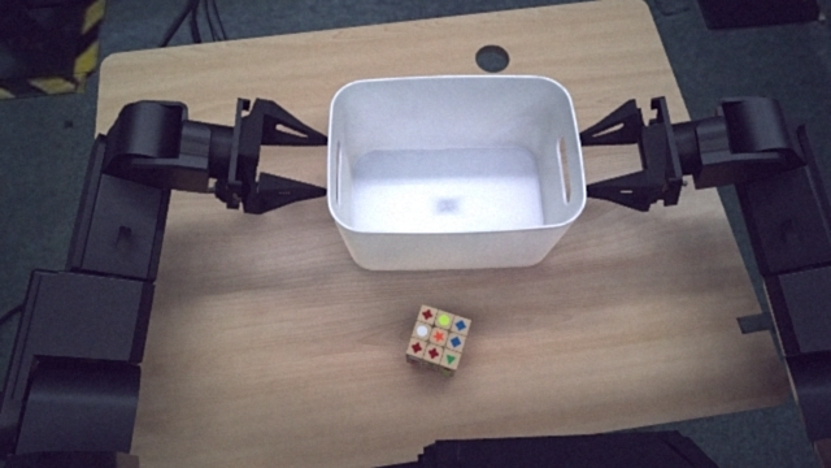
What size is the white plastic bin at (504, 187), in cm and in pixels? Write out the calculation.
Real size ≈ 27.1 cm
Edges: (327, 175), (582, 168)
Size in pixels = √((582 − 327)² + (175 − 168)²) = 255 px
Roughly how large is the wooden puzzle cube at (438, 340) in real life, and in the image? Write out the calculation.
Real size ≈ 5.6 cm
Edges: (413, 332), (463, 349)
Size in pixels = √((463 − 413)² + (349 − 332)²) = 53 px
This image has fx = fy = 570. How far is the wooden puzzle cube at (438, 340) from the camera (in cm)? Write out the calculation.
Distance from the camera = focal length × real size ÷ size in pixels = 570 × 5.6 ÷ 53 = 60.2 cm
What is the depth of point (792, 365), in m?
0.550
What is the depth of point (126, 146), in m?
0.541
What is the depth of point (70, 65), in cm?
160.9
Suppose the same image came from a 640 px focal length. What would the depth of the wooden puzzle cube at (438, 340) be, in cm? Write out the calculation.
Distance from the camera = focal length × real size ÷ size in pixels = 640 × 5.6 ÷ 53 = 67.6 cm
